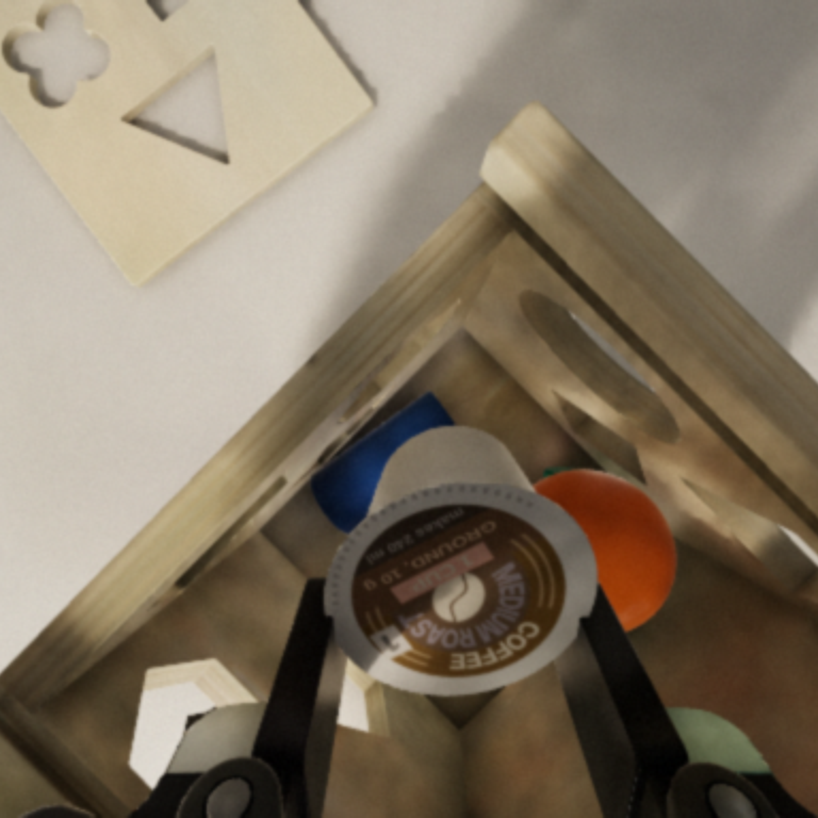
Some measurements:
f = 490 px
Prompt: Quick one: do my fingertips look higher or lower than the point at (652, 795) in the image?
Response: higher

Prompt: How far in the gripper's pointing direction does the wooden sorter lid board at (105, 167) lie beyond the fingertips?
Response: ~5.7 inches

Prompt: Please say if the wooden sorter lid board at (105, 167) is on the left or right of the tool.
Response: left

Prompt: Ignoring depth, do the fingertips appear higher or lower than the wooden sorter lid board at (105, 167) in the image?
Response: lower

